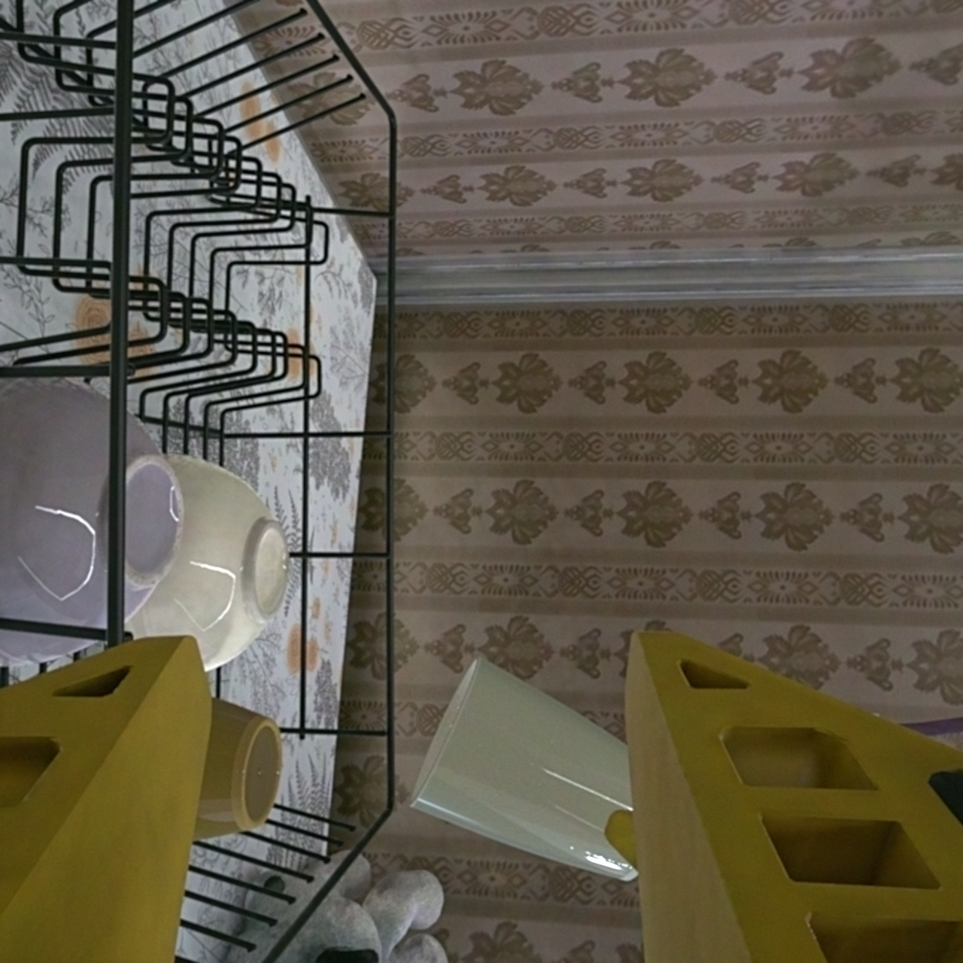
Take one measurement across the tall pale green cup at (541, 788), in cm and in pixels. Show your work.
Physical size ≈ 7.1 cm
Edge pixels: (518, 847), (574, 710)
Size in pixels = sqrt((574 - 518)^2 + (847 - 710)^2) = 148 px
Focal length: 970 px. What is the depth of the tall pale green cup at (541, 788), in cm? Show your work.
Distance from the camera = focal length * physical size / size in pixels = 970 * 7.1 / 148 = 46.5 cm
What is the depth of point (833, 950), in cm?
6.6
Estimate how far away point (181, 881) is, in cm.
10.3
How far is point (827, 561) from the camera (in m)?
0.941
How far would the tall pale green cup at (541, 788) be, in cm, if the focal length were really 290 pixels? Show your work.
Distance from the camera = focal length * physical size / size in pixels = 290 * 7.1 / 148 = 13.9 cm
